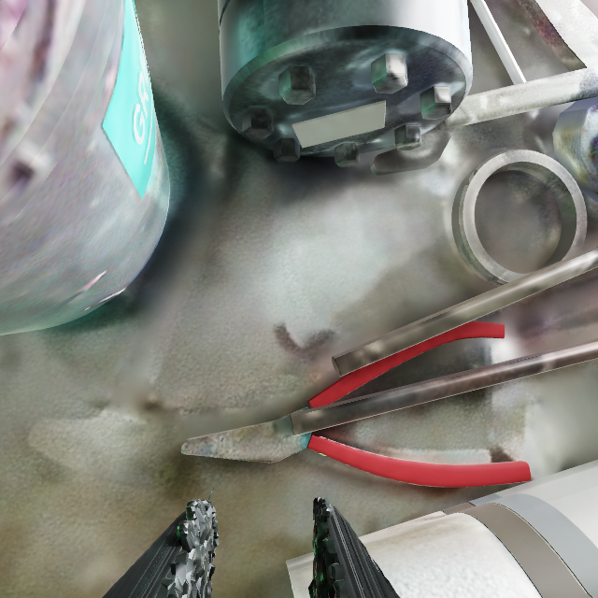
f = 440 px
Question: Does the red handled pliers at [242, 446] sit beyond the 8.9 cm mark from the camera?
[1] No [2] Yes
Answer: 2

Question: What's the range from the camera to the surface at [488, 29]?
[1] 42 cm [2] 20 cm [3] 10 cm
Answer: 2

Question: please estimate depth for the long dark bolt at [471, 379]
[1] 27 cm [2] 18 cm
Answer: 2

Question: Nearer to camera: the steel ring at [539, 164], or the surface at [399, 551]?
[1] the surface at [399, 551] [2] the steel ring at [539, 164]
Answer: 1

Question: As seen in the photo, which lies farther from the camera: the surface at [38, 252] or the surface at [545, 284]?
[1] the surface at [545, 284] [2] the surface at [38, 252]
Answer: 1

